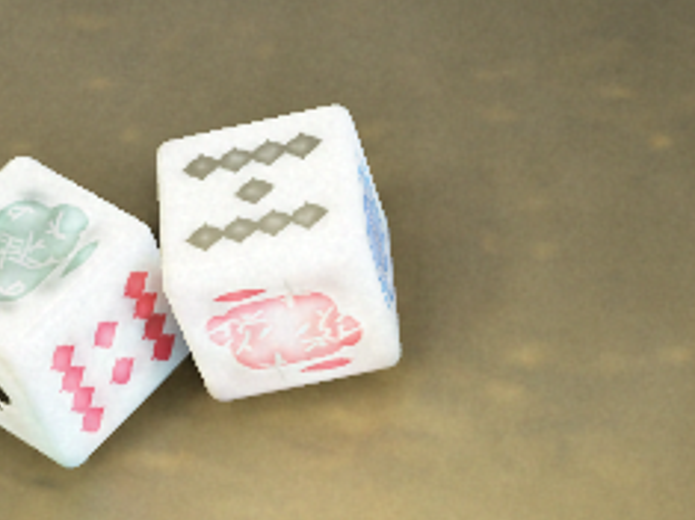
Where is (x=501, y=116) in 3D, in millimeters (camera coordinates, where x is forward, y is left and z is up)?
(269, -13, 12)

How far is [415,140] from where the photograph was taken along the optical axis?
0.269 m

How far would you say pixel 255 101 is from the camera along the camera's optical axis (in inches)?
10.88

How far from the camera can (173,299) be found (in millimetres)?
244

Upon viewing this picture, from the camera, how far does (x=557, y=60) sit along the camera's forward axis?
10.69 inches

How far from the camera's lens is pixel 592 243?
0.845ft

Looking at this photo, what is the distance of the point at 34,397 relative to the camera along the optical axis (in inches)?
9.67

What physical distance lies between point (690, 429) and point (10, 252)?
5.5 centimetres

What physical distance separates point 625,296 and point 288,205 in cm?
2.9

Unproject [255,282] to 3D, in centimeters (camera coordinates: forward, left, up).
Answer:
(24.3, 0.7, -0.2)

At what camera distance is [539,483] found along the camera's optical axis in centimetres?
24.3

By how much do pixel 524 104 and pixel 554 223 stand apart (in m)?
0.014

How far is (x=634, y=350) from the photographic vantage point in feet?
0.819
